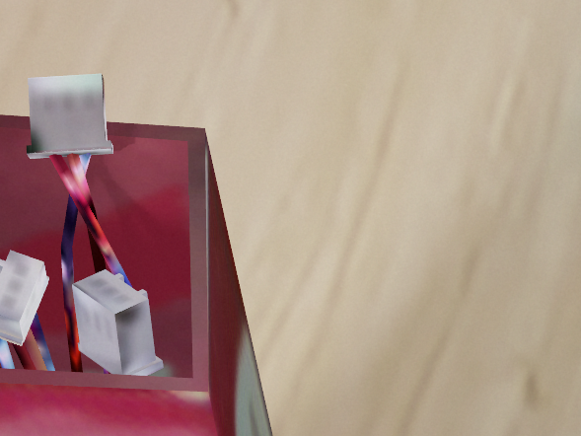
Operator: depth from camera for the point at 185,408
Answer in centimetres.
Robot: 50.8cm.
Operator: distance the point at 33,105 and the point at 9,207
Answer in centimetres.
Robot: 2.0cm.
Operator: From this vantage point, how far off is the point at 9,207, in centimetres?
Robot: 54.9cm.
